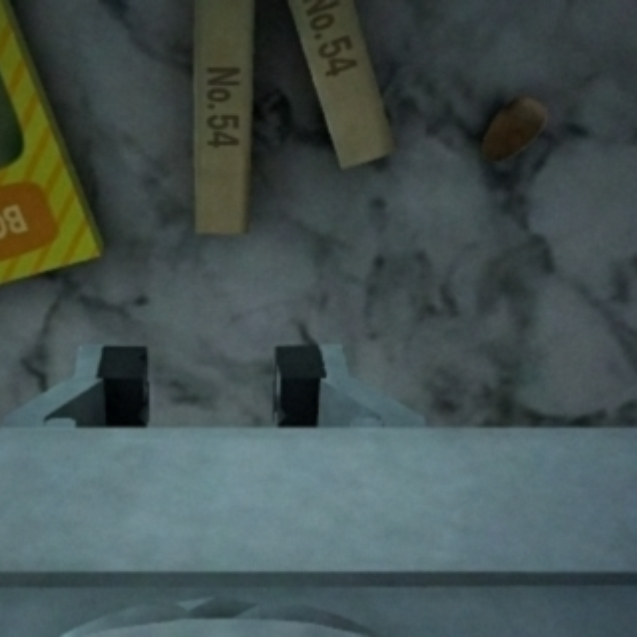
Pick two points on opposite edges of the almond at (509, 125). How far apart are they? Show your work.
True span ≈ 1.3 cm
Edge pixels: (497, 113), (529, 145)
Span in the image = √((529 − 497)² + (145 − 113)²) = 45 px
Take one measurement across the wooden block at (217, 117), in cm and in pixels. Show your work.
True span ≈ 1.5 cm
Edge pixels: (195, 117), (250, 117)
Span in the image = 250 − 195 = 55 px
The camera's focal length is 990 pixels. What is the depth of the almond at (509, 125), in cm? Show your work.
Distance from the camera = focal length × true span / span in the image = 990 × 1.3 / 45 = 28.6 cm
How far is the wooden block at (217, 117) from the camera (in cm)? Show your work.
Distance from the camera = focal length × true span / span in the image = 990 × 1.5 / 55 = 27.0 cm
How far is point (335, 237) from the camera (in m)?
0.311
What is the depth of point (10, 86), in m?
0.280
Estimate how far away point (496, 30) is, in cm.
27.9
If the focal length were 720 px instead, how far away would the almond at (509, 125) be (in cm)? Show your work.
Distance from the camera = focal length × true span / span in the image = 720 × 1.3 / 45 = 20.8 cm
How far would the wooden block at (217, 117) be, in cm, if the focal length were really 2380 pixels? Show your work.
Distance from the camera = focal length × true span / span in the image = 2380 × 1.5 / 55 = 64.9 cm
